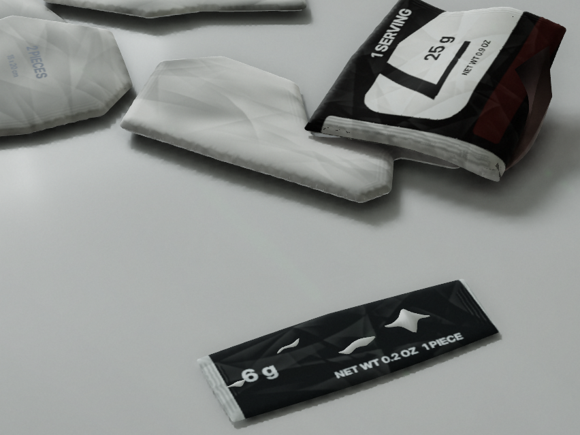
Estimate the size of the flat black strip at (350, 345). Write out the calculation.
Physical size ≈ 11.3 cm
Opposite edges: (214, 391), (481, 302)
Size in the image = √((481 − 214)² + (391 − 302)²) = 281 px
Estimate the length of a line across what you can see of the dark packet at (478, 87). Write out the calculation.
Physical size ≈ 9.4 cm
Opposite edges: (353, 54), (548, 106)
Size in the image = √((548 − 353)² + (106 − 54)²) = 202 px
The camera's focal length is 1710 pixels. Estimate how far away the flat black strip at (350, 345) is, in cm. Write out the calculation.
Distance from the camera = focal length × physical size / size in the image = 1710 × 11.3 / 281 = 68.8 cm
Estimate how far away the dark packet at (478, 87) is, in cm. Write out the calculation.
Distance from the camera = focal length × physical size / size in the image = 1710 × 9.4 / 202 = 79.6 cm
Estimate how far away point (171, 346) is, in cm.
66.0
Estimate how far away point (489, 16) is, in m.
0.777
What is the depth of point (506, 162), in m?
0.729
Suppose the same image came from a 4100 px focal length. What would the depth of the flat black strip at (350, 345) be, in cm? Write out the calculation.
Distance from the camera = focal length × physical size / size in the image = 4100 × 11.3 / 281 = 164.9 cm
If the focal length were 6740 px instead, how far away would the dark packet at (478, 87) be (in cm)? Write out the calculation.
Distance from the camera = focal length × physical size / size in the image = 6740 × 9.4 / 202 = 313.6 cm
